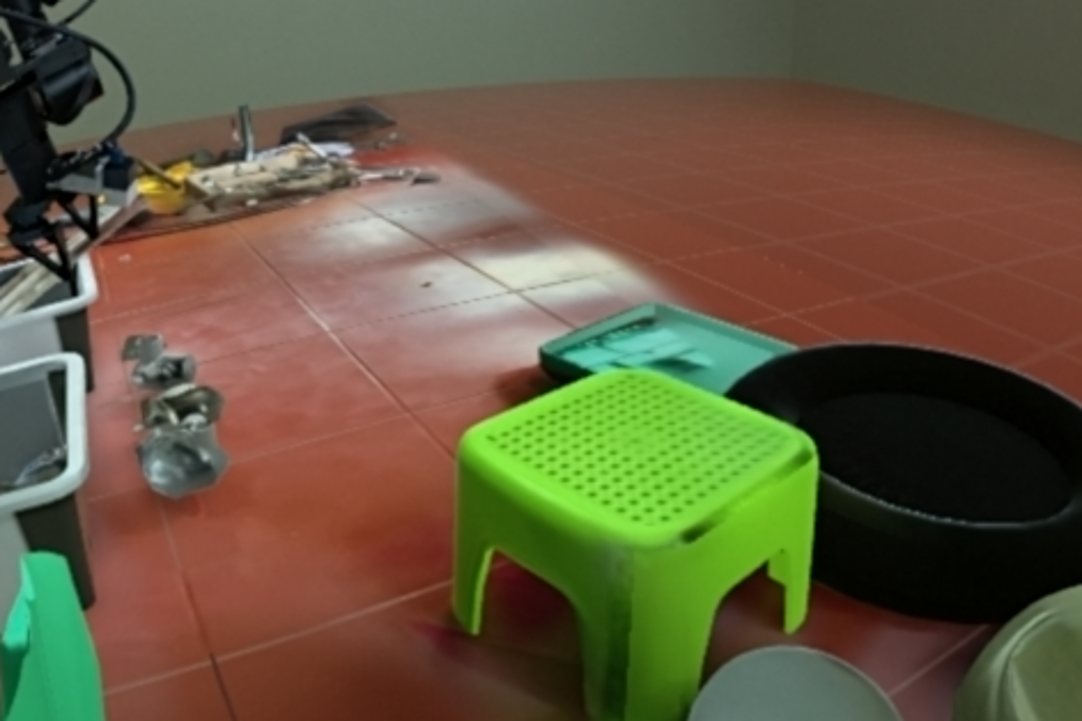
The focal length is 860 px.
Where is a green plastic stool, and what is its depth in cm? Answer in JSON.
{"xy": [541, 476], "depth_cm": 56.6}
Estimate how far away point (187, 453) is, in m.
0.780
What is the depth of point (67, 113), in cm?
71.5
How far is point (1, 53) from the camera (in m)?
0.640
